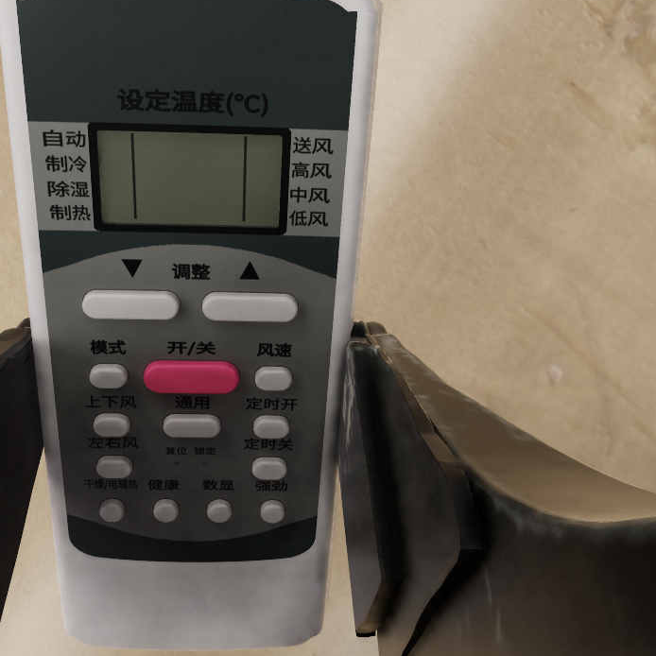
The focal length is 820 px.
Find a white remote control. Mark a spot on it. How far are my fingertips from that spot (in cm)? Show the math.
Where the fingertips would meet: at (196, 327), depth: about 14.3 cm
White remote control: at (216, 269), depth: about 12.6 cm
Forward = object depth - fingertip depth = 12.6 - 14.3 = -1.7 cm
Right of the fingertips: about 0.5 cm
Down from the fingertips: about -1.0 cm
Distance = sqrt(forward^2 + right^2 + down^2) = sqrt((-1.7)^2 + 0.5^2 + (-1.0)^2) = 2.0 cm
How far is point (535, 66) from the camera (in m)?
0.262
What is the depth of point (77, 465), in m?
0.142
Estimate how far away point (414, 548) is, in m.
0.097
